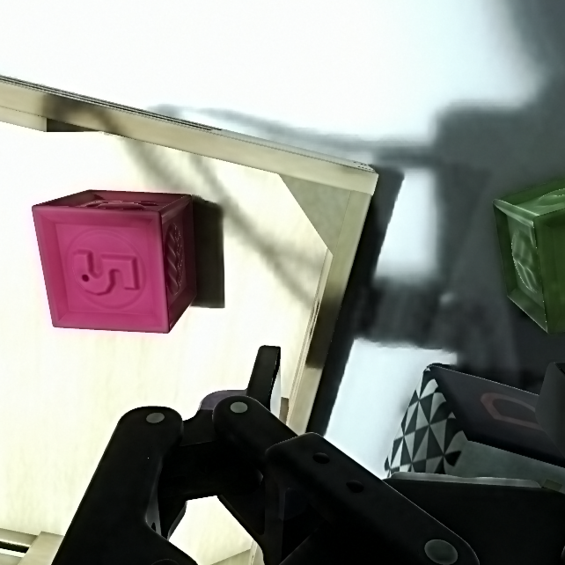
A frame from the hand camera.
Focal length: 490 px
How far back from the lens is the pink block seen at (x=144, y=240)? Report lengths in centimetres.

approximately 21.0 centimetres

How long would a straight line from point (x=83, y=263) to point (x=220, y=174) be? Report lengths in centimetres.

approximately 7.9 centimetres

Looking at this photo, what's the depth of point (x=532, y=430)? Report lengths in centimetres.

approximately 22.0 centimetres

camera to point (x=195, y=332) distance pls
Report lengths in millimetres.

approximately 274 millimetres

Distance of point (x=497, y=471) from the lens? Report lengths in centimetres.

approximately 20.2 centimetres

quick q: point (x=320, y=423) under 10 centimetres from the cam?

no

